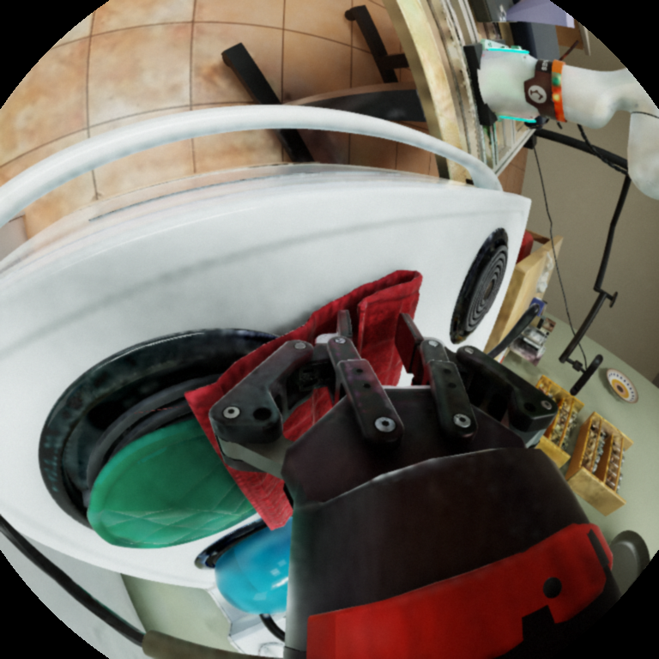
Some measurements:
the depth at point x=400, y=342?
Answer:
approximately 16.2 centimetres
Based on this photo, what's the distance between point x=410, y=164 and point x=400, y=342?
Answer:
approximately 162.9 centimetres
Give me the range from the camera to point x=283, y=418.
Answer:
approximately 10.9 centimetres
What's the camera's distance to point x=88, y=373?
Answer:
approximately 8.8 centimetres
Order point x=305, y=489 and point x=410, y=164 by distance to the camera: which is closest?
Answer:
point x=305, y=489
